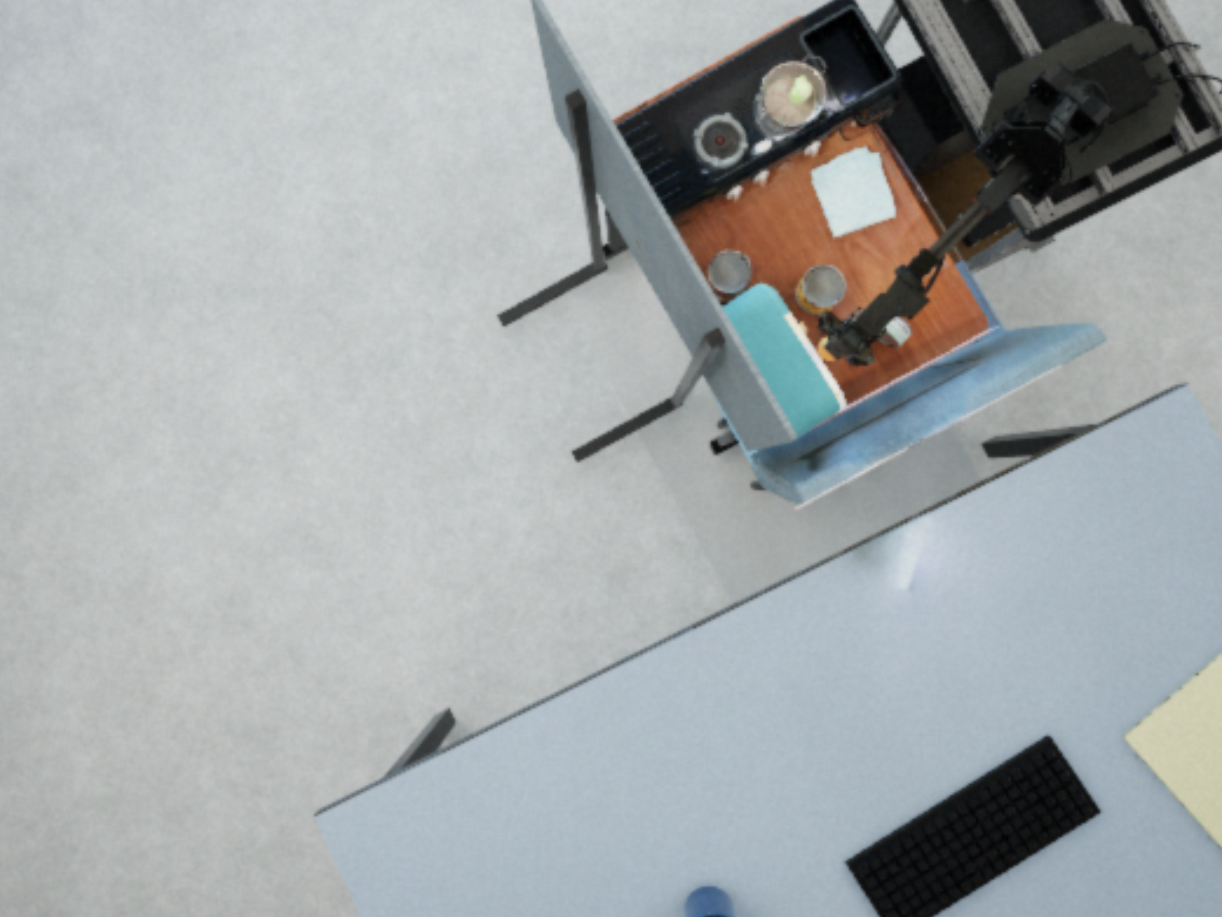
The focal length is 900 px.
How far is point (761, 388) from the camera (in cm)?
113.2
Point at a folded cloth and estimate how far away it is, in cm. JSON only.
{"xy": [843, 186], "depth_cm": 144.3}
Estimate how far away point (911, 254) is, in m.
1.44
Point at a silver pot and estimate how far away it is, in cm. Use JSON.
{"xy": [800, 113], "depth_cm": 140.5}
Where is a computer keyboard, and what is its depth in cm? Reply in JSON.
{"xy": [1019, 822], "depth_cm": 133.4}
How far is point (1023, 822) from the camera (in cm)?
134.1
